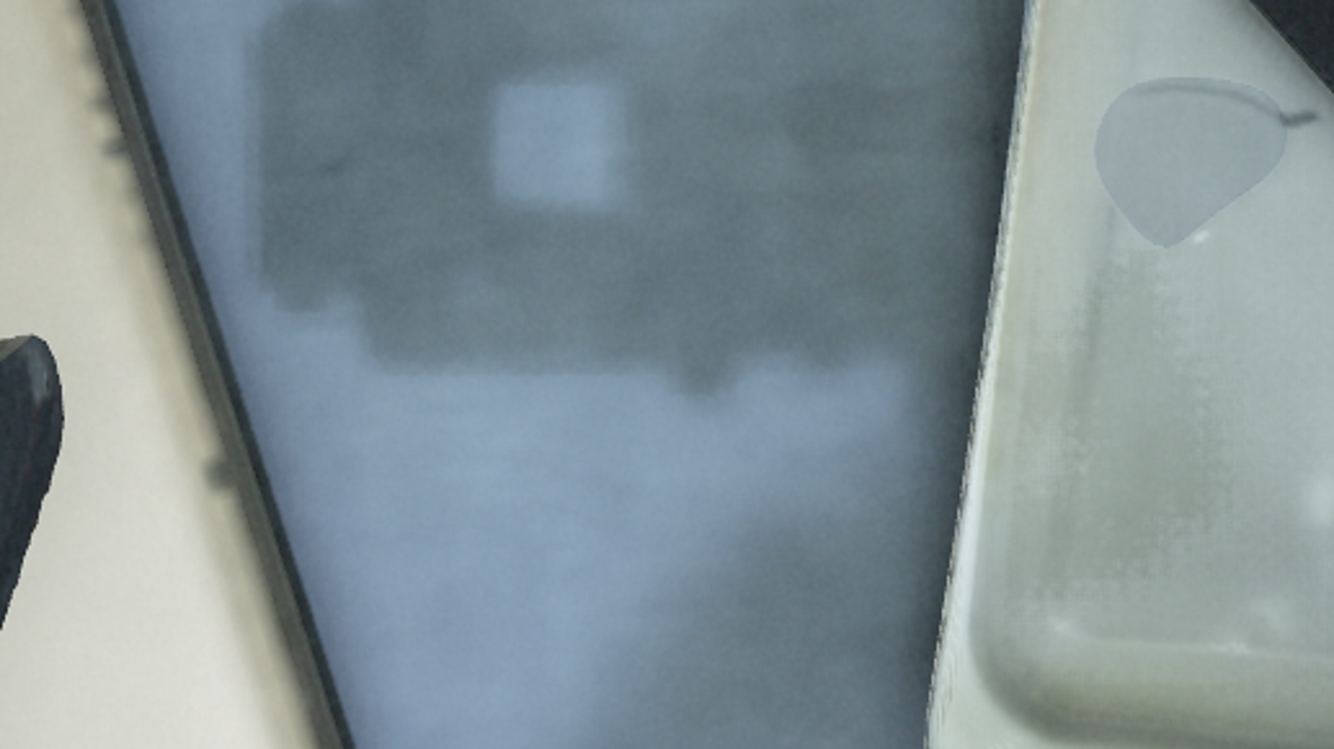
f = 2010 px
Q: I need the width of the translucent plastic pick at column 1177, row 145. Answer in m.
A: That'd be about 0.017 m.
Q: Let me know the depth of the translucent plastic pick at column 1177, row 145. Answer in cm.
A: The camera is 19.2 cm from the translucent plastic pick at column 1177, row 145.
